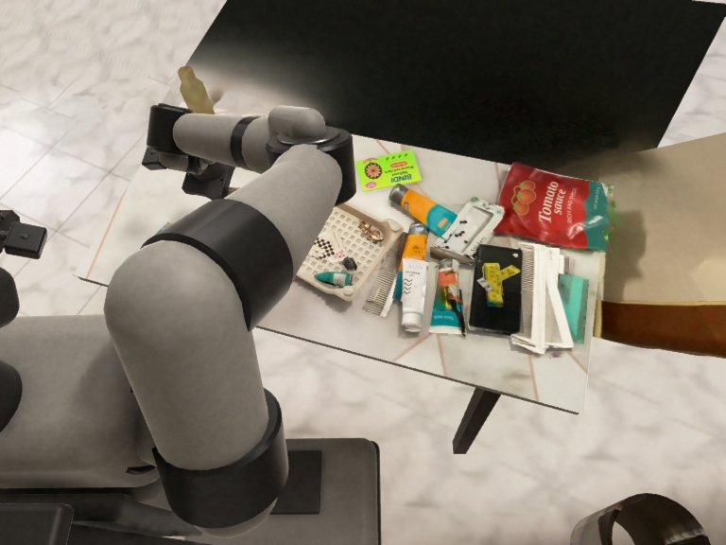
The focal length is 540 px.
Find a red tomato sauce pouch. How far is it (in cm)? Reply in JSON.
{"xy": [549, 205], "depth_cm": 100.2}
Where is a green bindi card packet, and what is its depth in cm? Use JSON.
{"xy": [397, 163], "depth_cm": 109.2}
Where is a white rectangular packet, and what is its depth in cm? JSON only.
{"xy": [484, 218], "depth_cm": 101.3}
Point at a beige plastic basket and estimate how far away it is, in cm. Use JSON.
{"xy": [394, 231], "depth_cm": 96.8}
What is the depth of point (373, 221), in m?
1.015
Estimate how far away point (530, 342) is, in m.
0.887
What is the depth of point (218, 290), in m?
0.313
